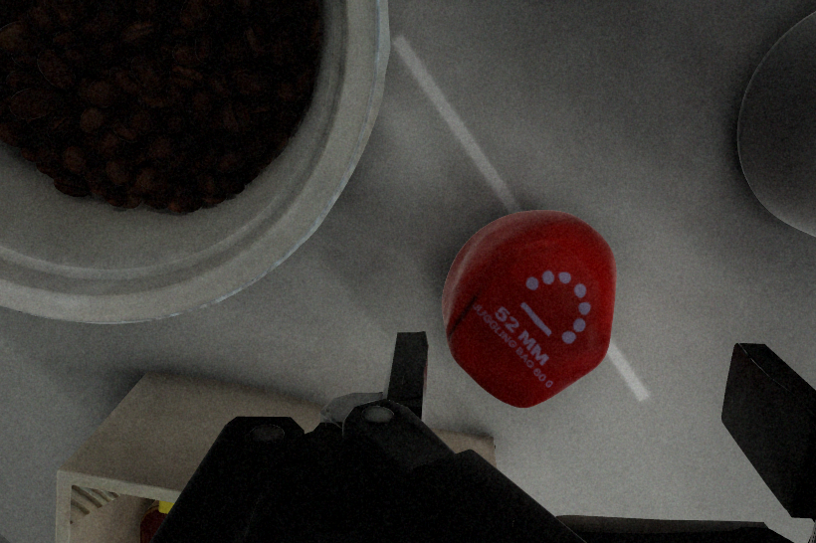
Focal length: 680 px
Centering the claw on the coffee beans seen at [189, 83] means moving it 10.2 centimetres to the left and 6.5 centimetres up.
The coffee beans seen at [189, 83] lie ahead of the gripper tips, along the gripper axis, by 4.0 centimetres.
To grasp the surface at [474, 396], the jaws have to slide left.
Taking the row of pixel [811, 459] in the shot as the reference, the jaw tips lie above it.
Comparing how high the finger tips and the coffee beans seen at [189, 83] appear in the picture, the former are lower.
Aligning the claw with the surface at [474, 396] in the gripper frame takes 2.0 centimetres to the left and 4.8 centimetres down.
